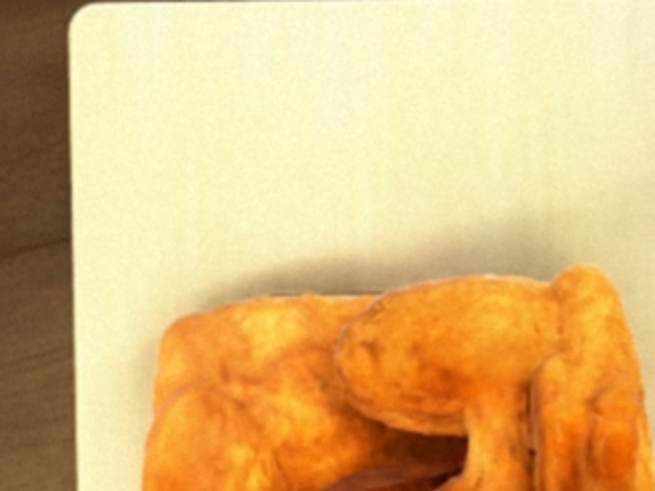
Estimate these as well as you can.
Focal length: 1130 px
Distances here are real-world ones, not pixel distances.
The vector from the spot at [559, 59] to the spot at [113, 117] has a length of 11 cm.
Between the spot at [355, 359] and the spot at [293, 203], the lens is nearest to the spot at [355, 359].
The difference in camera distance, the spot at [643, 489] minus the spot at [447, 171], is -6 cm.
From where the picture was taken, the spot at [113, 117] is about 28 cm away.
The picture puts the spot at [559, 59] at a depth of 27 cm.
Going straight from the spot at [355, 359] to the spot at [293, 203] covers 6 cm.
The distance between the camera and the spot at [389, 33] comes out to 28 cm.
